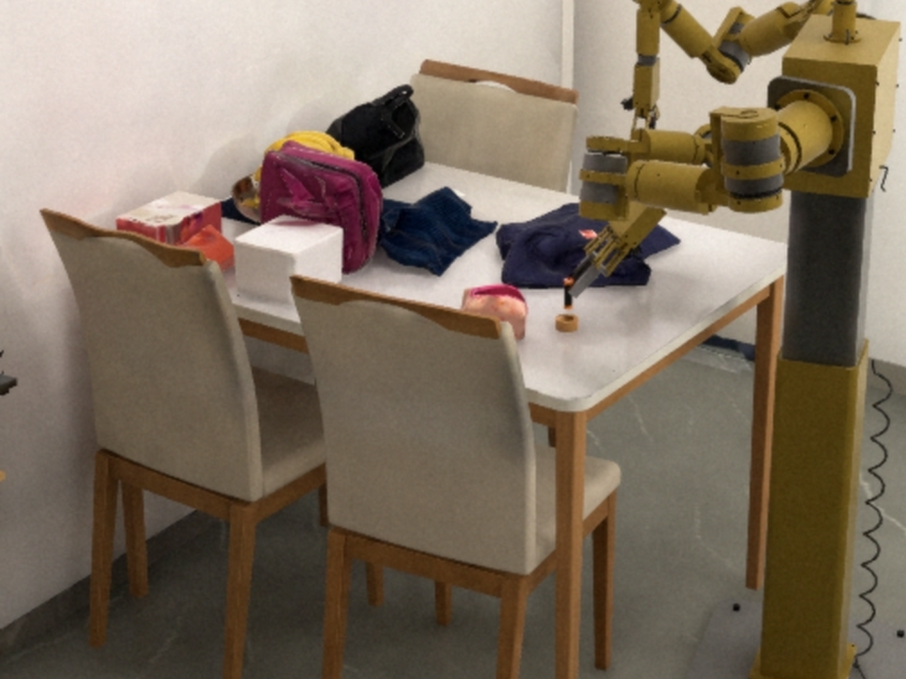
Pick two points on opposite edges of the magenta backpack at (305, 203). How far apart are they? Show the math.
Actual size ≈ 25.8 cm
Edge pixels: (259, 188), (377, 226)
Size in the image = √((377 − 259)² + (226 − 188)²) = 124 px
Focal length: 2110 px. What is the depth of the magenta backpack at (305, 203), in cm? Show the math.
Depth = focal length × actual size ÷ size in the image = 2110 × 25.8 ÷ 124 = 439.0 cm
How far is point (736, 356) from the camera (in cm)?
583.3
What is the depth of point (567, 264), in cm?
426.4
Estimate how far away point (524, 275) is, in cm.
420.2
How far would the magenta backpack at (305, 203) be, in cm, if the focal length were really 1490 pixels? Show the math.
Depth = focal length × actual size ÷ size in the image = 1490 × 25.8 ÷ 124 = 310.0 cm
